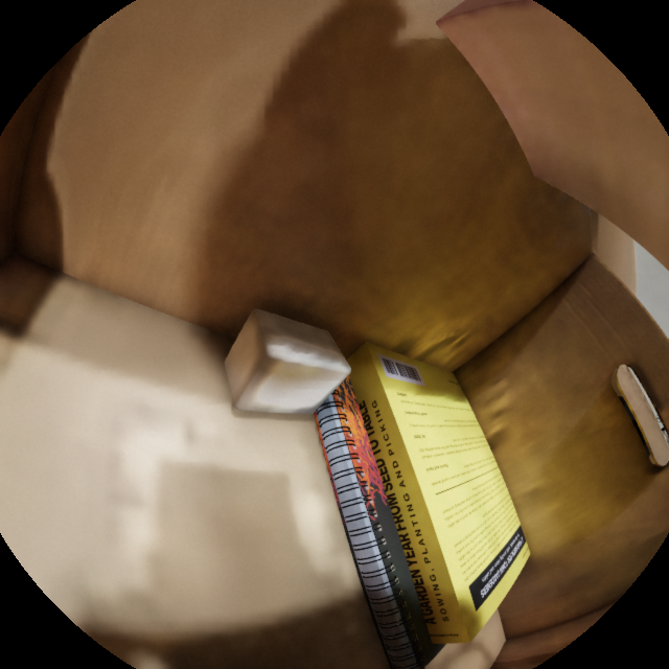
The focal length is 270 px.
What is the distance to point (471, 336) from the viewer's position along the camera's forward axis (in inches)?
8.78

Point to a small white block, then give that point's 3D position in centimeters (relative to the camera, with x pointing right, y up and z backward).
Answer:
(304, 359), at (-1.3, -1.1, -12.0)

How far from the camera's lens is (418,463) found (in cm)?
13.5

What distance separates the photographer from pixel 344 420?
6.19 inches

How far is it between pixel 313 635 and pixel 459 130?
0.780 feet

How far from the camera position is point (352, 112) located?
0.081 metres

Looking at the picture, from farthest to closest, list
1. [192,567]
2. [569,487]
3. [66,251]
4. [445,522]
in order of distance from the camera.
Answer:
[569,487], [445,522], [66,251], [192,567]

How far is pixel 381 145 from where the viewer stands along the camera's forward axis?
94mm

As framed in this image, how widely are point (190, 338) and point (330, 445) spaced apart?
0.101 metres

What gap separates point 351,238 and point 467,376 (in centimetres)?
20.3

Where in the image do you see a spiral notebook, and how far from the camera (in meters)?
(346,460), 0.138 meters

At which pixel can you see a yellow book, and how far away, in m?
(458, 485), 0.143 m

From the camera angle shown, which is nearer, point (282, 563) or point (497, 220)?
point (282, 563)

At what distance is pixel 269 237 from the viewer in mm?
117

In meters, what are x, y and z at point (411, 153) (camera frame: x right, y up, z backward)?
(0.034, 0.081, -0.098)

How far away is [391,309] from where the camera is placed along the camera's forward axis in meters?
0.172

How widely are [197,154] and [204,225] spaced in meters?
0.033

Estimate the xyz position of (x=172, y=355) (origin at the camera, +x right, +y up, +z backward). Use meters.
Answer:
(-0.082, -0.011, -0.119)

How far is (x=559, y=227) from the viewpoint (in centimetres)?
14.3

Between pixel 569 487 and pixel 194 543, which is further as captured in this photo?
pixel 569 487
